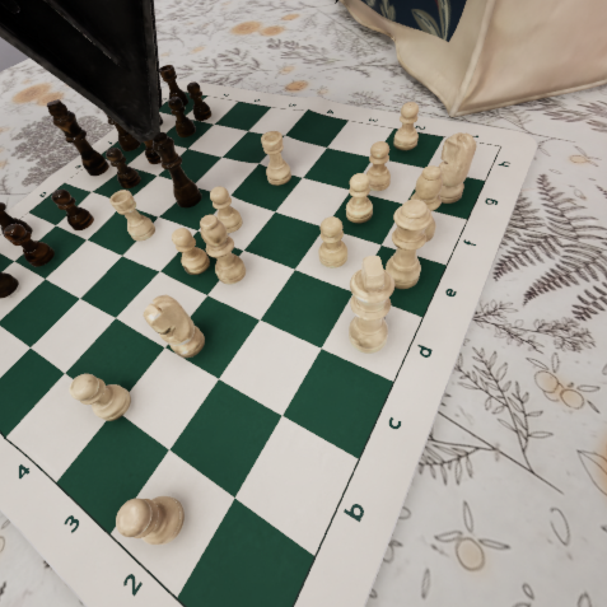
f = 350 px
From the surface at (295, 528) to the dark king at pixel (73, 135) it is 296 millimeters.
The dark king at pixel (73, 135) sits 254 millimeters from the camera.
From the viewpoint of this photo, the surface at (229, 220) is 218 millimeters away.
